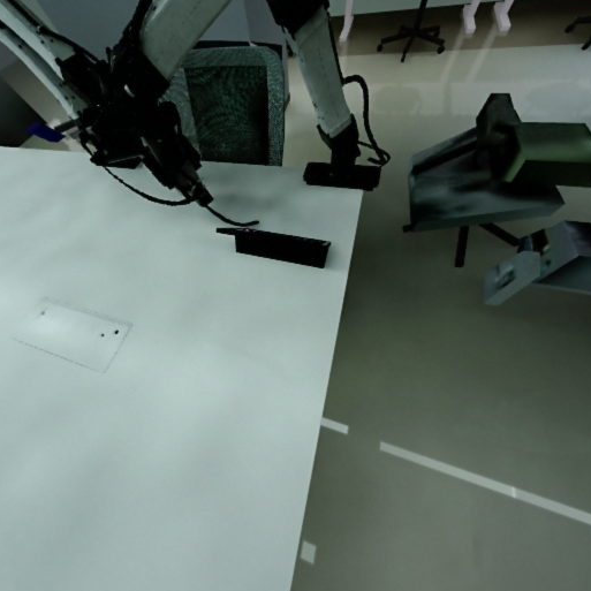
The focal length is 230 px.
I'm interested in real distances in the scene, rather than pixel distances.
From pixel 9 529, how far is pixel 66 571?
0.436ft

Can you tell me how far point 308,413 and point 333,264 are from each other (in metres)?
0.309

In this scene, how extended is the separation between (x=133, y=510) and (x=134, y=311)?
0.363 metres

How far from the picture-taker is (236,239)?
1.742 feet

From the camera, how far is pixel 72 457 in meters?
0.386

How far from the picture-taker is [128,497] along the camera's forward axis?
364 millimetres

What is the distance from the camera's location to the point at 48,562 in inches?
13.08

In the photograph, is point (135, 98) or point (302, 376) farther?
point (302, 376)

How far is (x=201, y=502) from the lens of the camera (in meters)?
0.361

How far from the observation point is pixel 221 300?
50.3 cm

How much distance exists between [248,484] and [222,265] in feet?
1.403

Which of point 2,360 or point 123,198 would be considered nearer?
point 2,360

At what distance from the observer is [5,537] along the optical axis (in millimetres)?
343

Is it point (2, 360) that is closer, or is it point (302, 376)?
point (302, 376)

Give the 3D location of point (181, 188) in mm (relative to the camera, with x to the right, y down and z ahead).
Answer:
(-237, -220, 426)

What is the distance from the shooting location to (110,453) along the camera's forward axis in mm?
388

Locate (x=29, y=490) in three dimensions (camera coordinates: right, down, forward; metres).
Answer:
(-0.474, 0.342, 0.367)
